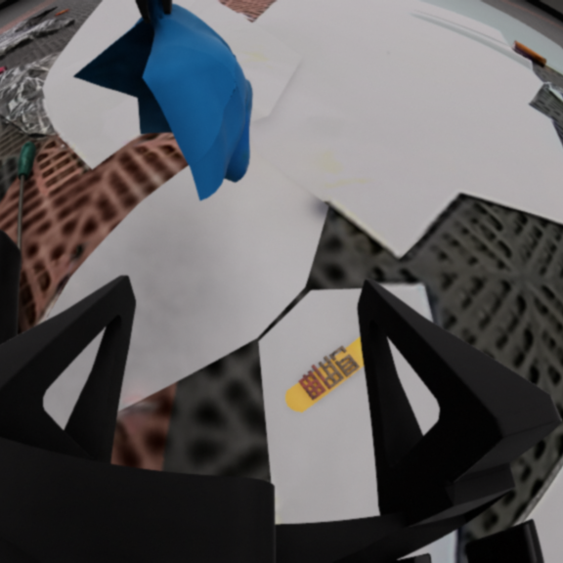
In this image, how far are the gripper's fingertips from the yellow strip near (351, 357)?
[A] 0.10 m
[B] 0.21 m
[B]
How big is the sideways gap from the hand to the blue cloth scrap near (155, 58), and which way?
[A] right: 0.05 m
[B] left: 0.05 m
[B]
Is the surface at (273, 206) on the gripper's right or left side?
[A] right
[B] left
[A]
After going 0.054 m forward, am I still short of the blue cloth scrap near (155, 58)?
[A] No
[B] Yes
[B]
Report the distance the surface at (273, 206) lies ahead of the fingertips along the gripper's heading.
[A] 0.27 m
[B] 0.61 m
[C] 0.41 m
[A]
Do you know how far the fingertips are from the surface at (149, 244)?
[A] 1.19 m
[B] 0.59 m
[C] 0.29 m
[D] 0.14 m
[C]
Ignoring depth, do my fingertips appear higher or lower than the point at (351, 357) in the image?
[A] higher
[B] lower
[A]
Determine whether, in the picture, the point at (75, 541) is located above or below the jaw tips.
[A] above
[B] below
[B]
